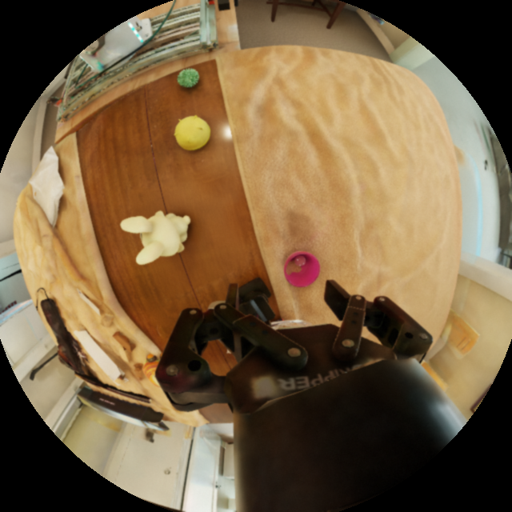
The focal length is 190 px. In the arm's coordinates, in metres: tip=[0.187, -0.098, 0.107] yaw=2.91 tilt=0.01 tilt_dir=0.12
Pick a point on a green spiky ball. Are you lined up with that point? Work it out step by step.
Green spiky ball: pixel (190, 81)
Where the gripper would land: (266, 250)
Error right in the picture ≈ -0.128 m
Error up in the picture ≈ 0.307 m
Picture right, in the arm's axes = (cos(yaw), sin(yaw)) = (cos(2.91), sin(2.91)) = (-0.973, 0.230)
Picture up, in the arm's axes = (-sin(yaw), cos(yaw)) = (-0.230, -0.973)
Move = error right · picture right + error up · picture up = -0.128 · (-0.973, 0.230) + 0.307 · (-0.230, -0.973) = (0.054, -0.328) m
New position = tip + move = (0.187, -0.098) + (0.054, -0.328) = (0.241, -0.426) m
Distance to move = √(0.054² + (-0.328)²) = 0.332 m
Lined up (within 0.02 m)? 0.332 ≥ 0.02, so no
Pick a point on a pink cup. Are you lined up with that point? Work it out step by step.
Pink cup: pixel (310, 271)
Where the gripper would land: (266, 250)
Error right in the picture ≈ 0.076 m
Error up in the picture ≈ -0.036 m
Picture right, in the arm's axes = (cos(yaw), sin(yaw)) = (cos(2.91), sin(2.91)) = (-0.973, 0.230)
Picture up, in the arm's axes = (-sin(yaw), cos(yaw)) = (-0.230, -0.973)
Move = error right · picture right + error up · picture up = 0.076 · (-0.973, 0.230) + (-0.036) · (-0.230, -0.973) = (-0.066, 0.053) m
New position = tip + move = (0.187, -0.098) + (-0.066, 0.053) = (0.121, -0.045) m
Distance to move = √((-0.066)² + 0.053²) = 0.085 m
Lined up (within 0.02 m)? 0.085 ≥ 0.02, so no
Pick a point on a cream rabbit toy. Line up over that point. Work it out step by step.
Cream rabbit toy: pixel (154, 236)
Where the gripper would land: (266, 250)
Error right in the picture ≈ -0.147 m
Error up in the picture ≈ 0.043 m
Picture right, in the arm's axes = (cos(yaw), sin(yaw)) = (cos(2.91), sin(2.91)) = (-0.973, 0.230)
Picture up, in the arm's axes = (-sin(yaw), cos(yaw)) = (-0.230, -0.973)
Move = error right · picture right + error up · picture up = -0.147 · (-0.973, 0.230) + 0.043 · (-0.230, -0.973) = (0.133, -0.076) m
New position = tip + move = (0.187, -0.098) + (0.133, -0.076) = (0.320, -0.174) m
Distance to move = √(0.133² + (-0.076)²) = 0.153 m
Already lined up (within 0.02 m)? 0.153 ≥ 0.02, so no
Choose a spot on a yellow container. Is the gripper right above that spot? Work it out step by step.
Yellow container: pixel (188, 130)
Where the gripper would land: (266, 250)
Error right in the picture ≈ -0.119 m
Error up in the picture ≈ 0.197 m
Picture right, in the arm's axes = (cos(yaw), sin(yaw)) = (cos(2.91), sin(2.91)) = (-0.973, 0.230)
Picture up, in the arm's axes = (-sin(yaw), cos(yaw)) = (-0.230, -0.973)
Move = error right · picture right + error up · picture up = -0.119 · (-0.973, 0.230) + 0.197 · (-0.230, -0.973) = (0.070, -0.219) m
New position = tip + move = (0.187, -0.098) + (0.070, -0.219) = (0.257, -0.317) m
Distance to move = √(0.070² + (-0.219)²) = 0.230 m
Lined up (within 0.02 m)? 0.230 ≥ 0.02, so no
